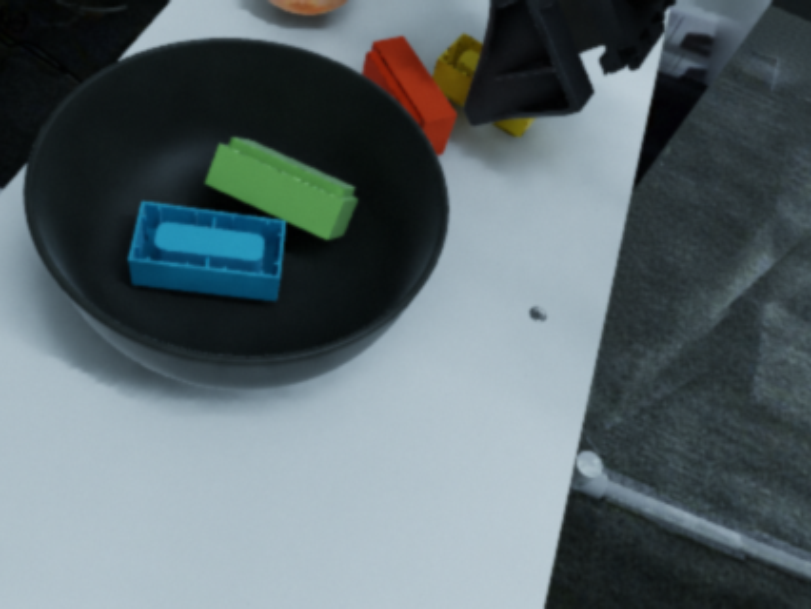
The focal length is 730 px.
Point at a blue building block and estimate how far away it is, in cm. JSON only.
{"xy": [231, 246], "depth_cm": 31.9}
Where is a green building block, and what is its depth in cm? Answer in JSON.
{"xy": [303, 191], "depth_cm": 32.7}
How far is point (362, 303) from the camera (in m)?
0.338
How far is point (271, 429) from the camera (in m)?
0.311
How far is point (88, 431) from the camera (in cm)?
29.6
